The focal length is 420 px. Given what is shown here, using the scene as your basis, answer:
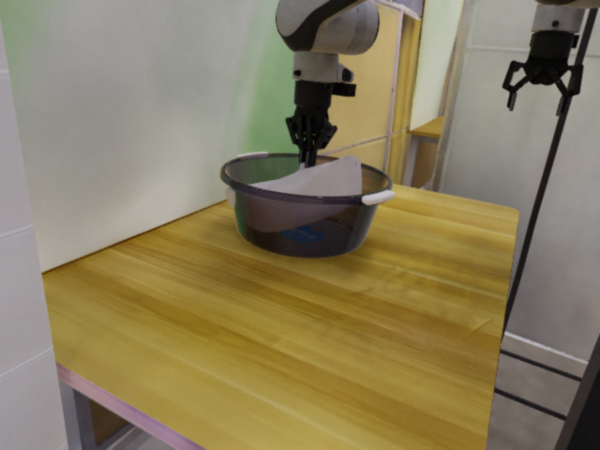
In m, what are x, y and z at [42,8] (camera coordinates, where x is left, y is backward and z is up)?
(0.418, -0.690, 0.351)

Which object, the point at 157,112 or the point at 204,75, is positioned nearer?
the point at 157,112

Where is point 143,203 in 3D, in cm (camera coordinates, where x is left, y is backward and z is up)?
(34.0, -92.3, 4.6)

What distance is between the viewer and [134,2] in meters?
0.850

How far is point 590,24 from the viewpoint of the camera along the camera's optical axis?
109.6 cm

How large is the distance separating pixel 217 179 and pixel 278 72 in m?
0.456

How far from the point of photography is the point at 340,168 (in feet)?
2.743

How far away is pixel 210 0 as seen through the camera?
3.451 feet

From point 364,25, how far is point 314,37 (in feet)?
0.312

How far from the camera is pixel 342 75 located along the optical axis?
84.2 centimetres

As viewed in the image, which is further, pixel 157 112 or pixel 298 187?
pixel 157 112

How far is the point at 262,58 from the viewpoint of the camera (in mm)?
1276

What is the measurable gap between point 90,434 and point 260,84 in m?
1.079

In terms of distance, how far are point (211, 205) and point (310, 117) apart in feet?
1.365

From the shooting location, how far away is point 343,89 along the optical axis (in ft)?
2.813

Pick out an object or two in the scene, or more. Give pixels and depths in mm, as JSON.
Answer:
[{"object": "dark clothes rack", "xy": [558, 130], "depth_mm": 1199}, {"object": "dark translucent basin", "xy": [310, 233], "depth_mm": 818}]

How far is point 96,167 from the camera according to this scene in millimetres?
809

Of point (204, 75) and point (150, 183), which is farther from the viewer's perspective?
point (204, 75)
